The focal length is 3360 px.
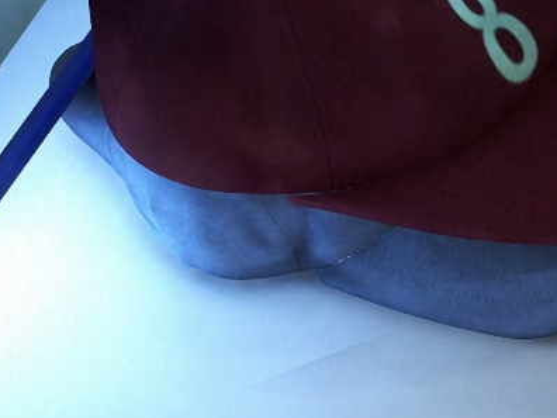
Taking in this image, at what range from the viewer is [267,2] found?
4.332 ft

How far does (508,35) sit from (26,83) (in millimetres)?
266

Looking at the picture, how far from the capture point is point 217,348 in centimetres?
138.2

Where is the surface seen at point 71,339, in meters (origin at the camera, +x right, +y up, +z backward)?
(-0.086, -0.054, -1.397)

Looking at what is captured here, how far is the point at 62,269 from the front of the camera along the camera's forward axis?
4.694 ft

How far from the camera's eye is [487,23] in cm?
135.8

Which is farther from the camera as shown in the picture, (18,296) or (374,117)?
(18,296)

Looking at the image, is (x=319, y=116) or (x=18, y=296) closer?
(x=319, y=116)

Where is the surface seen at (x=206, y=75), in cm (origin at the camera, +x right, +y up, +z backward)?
(-2.9, 5.3, -133.5)

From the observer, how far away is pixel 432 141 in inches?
52.77

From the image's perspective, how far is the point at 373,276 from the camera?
138.9cm

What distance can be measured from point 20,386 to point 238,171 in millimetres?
132

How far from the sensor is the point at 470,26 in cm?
135.0

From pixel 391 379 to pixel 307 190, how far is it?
0.09 m

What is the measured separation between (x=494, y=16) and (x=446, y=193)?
80 millimetres

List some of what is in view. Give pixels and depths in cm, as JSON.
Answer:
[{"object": "maroon cap", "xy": [207, 95], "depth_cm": 133.6}]

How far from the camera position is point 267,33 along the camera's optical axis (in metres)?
1.32
